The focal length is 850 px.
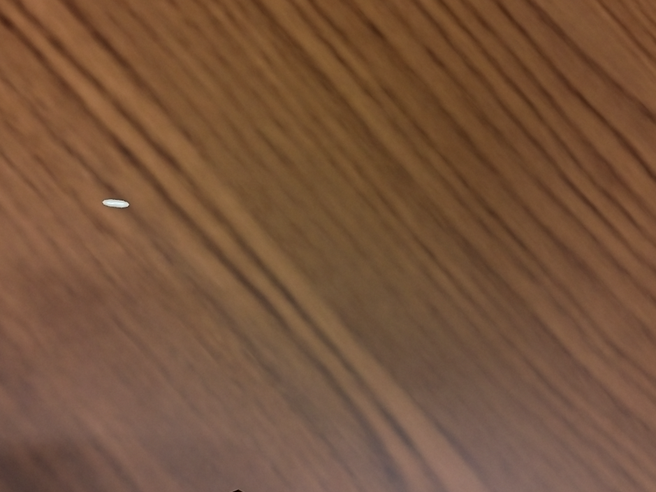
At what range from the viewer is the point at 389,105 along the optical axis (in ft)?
0.72

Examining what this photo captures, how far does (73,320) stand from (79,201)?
0.088 ft

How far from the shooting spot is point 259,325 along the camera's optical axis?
0.20 m

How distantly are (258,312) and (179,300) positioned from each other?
1.8 cm

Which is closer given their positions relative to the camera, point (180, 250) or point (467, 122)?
point (180, 250)

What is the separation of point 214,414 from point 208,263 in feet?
0.11

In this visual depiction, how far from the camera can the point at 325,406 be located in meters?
0.19

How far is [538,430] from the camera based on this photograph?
207 millimetres

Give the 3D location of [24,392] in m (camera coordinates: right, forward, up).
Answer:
(-0.063, 0.177, -0.030)

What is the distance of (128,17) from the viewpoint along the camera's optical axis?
0.20m

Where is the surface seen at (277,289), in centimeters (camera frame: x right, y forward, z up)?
(-1.2, 19.8, -1.0)

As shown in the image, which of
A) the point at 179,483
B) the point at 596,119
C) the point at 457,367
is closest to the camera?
the point at 179,483

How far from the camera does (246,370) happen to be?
19.1cm

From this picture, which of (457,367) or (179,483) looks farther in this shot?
(457,367)

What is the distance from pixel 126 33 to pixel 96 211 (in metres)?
0.04

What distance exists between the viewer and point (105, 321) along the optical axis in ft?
0.61

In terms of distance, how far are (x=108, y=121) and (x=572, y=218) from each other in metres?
0.12

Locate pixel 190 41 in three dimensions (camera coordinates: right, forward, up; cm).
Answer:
(-3.4, 20.8, 5.0)

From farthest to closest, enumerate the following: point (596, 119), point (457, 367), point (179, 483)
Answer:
point (596, 119), point (457, 367), point (179, 483)

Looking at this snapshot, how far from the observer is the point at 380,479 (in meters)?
0.19

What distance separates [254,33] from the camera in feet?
0.70

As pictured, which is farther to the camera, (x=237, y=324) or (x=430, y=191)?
(x=430, y=191)

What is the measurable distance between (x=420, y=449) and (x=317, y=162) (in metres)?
0.07
